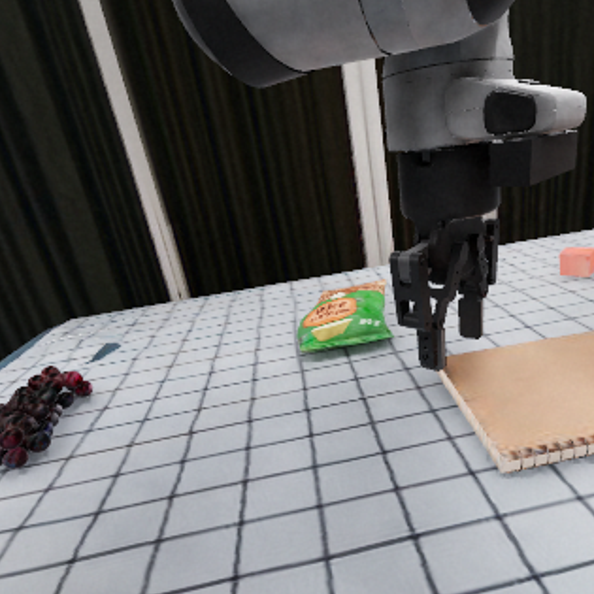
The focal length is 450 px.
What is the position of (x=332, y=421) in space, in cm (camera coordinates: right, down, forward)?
(3.3, 10.3, 35.0)

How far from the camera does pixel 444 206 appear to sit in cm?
31.3

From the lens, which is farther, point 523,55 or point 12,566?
point 523,55

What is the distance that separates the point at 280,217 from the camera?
1.075 metres

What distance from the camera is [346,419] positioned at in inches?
13.71

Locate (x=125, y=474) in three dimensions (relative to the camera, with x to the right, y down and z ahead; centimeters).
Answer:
(-12.1, 13.4, 33.9)

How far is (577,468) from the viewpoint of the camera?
9.54 inches

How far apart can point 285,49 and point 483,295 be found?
0.248 metres

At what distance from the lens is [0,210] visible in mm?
899

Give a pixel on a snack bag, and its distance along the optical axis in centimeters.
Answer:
(323, 321), 50.3 centimeters

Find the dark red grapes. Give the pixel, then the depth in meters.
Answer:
(40, 404), 0.413 meters

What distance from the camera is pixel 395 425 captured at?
32.7 cm

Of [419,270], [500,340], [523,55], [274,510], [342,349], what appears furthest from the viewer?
[523,55]

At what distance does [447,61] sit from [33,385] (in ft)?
1.503

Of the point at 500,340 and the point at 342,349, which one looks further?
the point at 342,349

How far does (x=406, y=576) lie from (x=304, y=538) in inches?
2.46

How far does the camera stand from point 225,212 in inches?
43.61

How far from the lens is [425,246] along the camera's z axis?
1.059 ft

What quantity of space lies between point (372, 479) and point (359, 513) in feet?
0.098
